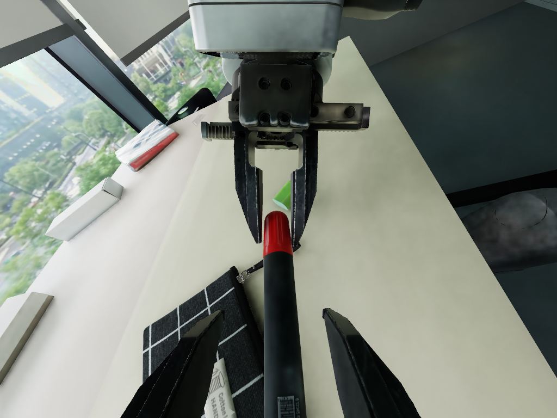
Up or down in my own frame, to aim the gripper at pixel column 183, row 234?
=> Down
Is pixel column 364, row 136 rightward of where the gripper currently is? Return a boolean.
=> True
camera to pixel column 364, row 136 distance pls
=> Approximately 279 millimeters
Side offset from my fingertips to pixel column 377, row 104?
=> Right by 152 millimeters
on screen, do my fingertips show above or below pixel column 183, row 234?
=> Below
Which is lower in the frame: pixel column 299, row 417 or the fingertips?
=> Pixel column 299, row 417
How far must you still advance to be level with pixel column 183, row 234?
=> Approximately 221 millimeters
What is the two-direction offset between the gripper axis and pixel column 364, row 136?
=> Right by 121 millimeters, then up by 110 millimeters
